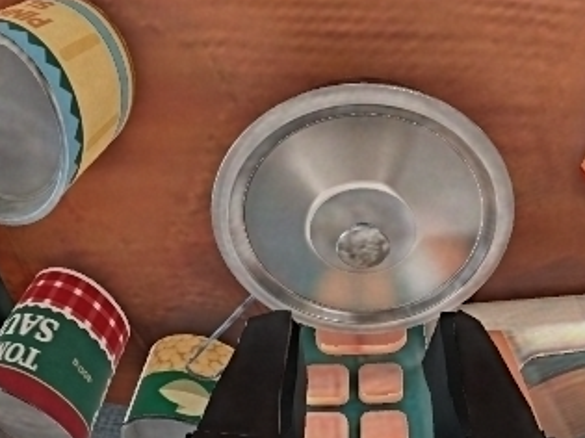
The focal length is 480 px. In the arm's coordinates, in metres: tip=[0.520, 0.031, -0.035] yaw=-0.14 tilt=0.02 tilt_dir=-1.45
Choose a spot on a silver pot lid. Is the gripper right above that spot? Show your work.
Silver pot lid: pixel (370, 216)
Spot straight below the gripper: (366, 253)
Gap right in the image ≈ 0.002 m
Gap up in the image ≈ 0.008 m
Image right, in the arm's axes = (cos(yaw), sin(yaw)) = (cos(-0.14), sin(-0.14)) = (0.990, -0.140)
Image up, in the arm's axes = (-sin(yaw), cos(yaw)) = (0.140, 0.990)
Move = gap right × image right + gap up × image up = 0.002 × (0.990, -0.140) + 0.008 × (0.140, 0.990) = (0.003, 0.008) m
Target = tip + move = (0.520, 0.031) + (0.003, 0.008) = (0.523, 0.039) m
Distance to move = √(0.003² + 0.008²) = 0.009 m
Lined up (within 0.02 m)? 0.009 < 0.02, so yes
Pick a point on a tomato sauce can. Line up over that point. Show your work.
Tomato sauce can: pixel (78, 353)
Spot straight below the gripper: (366, 253)
Gap right in the image ≈ -0.128 m
Gap up in the image ≈ -0.062 m
Image right, in the arm's axes = (cos(yaw), sin(yaw)) = (cos(-0.14), sin(-0.14)) = (0.990, -0.140)
Image up, in the arm's axes = (-sin(yaw), cos(yaw)) = (0.140, 0.990)
Move = gap right × image right + gap up × image up = -0.128 × (0.990, -0.140) + (-0.062) × (0.140, 0.990) = (-0.135, -0.043) m
Target = tip + move = (0.520, 0.031) + (-0.135, -0.043) = (0.385, -0.012) m
Distance to move = √((-0.135)² + (-0.043)²) = 0.142 m
Lined up already (within 0.02 m)? 0.142 ≥ 0.02, so no
